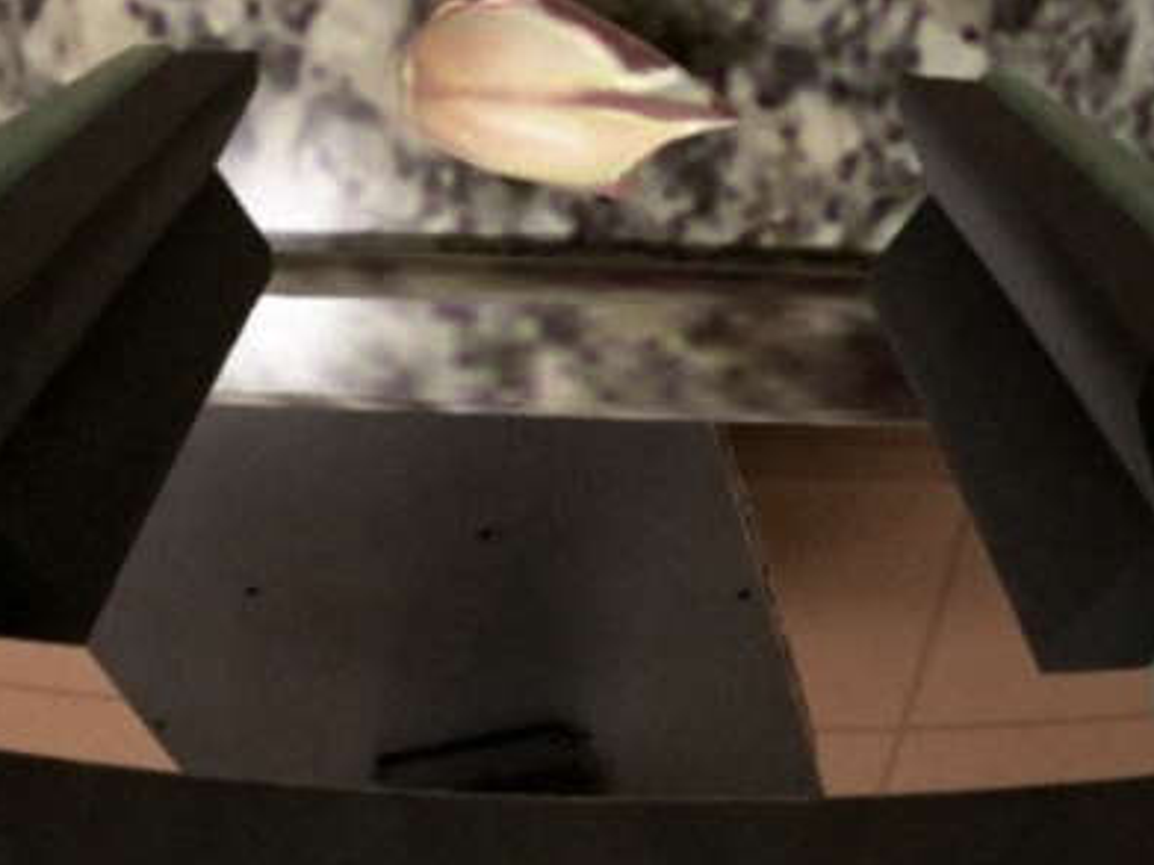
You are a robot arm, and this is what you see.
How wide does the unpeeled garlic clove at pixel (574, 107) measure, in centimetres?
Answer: 2.0 centimetres
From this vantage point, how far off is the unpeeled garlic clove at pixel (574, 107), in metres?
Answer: 0.118 metres
